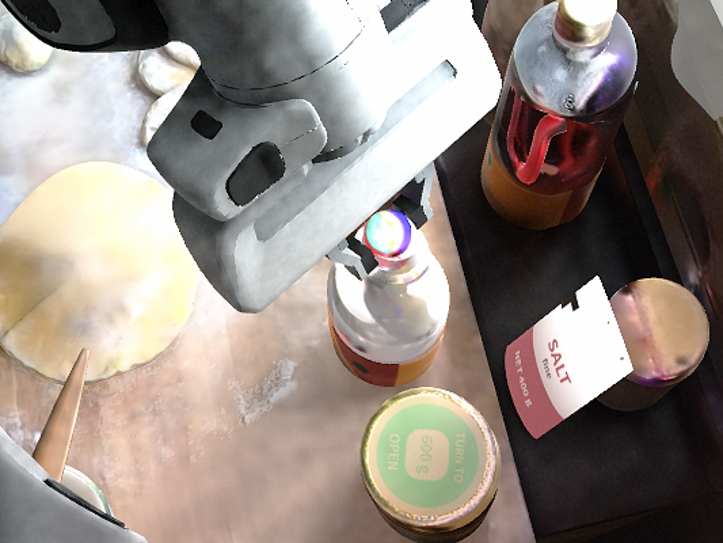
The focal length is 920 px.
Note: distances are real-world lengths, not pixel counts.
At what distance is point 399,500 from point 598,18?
1.047 feet

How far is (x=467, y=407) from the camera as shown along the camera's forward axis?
1.879ft

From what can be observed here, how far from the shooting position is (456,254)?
2.524 feet

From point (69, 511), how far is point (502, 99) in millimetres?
460

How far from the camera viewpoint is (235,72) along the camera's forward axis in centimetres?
41.0

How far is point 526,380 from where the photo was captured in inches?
27.86

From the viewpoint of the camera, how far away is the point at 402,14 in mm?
470

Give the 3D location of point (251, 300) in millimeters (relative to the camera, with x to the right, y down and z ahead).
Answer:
(-58, 15, 481)

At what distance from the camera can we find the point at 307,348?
29.42 inches

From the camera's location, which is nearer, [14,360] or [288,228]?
[288,228]

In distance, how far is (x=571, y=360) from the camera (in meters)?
0.66

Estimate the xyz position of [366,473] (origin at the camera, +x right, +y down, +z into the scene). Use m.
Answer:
(0.003, 0.124, 0.563)

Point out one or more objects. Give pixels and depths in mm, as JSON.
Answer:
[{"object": "bottle", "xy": [396, 302], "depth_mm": 575}, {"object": "yellow dough sheet", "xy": [68, 268], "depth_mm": 781}]

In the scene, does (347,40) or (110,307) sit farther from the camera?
(110,307)

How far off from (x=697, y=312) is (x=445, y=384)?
0.20m

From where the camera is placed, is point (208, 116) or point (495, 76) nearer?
point (208, 116)

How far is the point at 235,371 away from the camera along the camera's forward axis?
2.440 ft

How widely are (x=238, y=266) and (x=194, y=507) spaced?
31.5 centimetres
